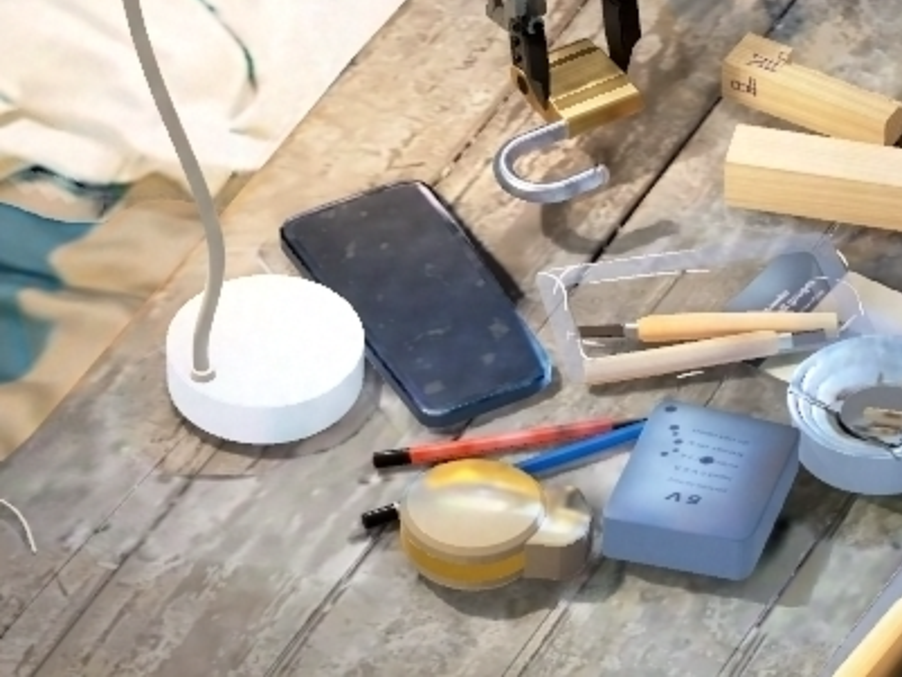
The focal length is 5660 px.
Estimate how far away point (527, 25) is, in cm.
295.9
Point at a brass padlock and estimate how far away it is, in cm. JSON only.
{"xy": [594, 97], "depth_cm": 299.6}
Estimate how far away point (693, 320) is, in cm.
291.2
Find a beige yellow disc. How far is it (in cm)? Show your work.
Pixel: (482, 511)
Opposite edges: (400, 524), (593, 524)
Size in the image = 593 - 400 = 193 px
Actual size ≈ 9.5 cm
Depth = focal length * actual size / size in the image = 5660 * 9.5 / 193 = 278.6 cm
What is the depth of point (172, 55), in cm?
344.7
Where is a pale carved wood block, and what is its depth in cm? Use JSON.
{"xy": [819, 104], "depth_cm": 304.7}
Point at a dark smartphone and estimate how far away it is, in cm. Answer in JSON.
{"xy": [426, 356], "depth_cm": 289.1}
